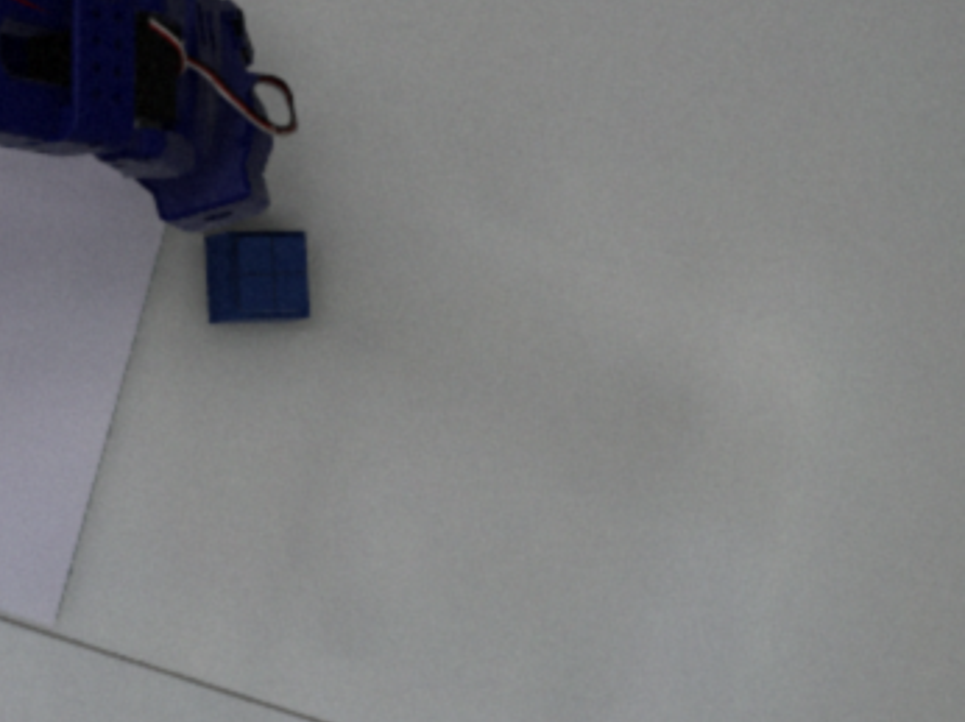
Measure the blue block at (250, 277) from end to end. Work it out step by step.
Actual size ≈ 3.6 cm
Endpoints: (206, 277), (306, 277)
Size in pixels = 306 − 206 = 100 px
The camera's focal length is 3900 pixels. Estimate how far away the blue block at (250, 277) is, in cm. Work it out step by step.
Distance = focal length × actual size ÷ size in pixels = 3900 × 3.6 ÷ 100 = 140.4 cm
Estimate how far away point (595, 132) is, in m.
1.45
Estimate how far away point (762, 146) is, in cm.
147.3
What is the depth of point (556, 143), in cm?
144.2
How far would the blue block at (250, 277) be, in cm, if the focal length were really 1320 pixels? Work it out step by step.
Distance = focal length × actual size ÷ size in pixels = 1320 × 3.6 ÷ 100 = 47.5 cm
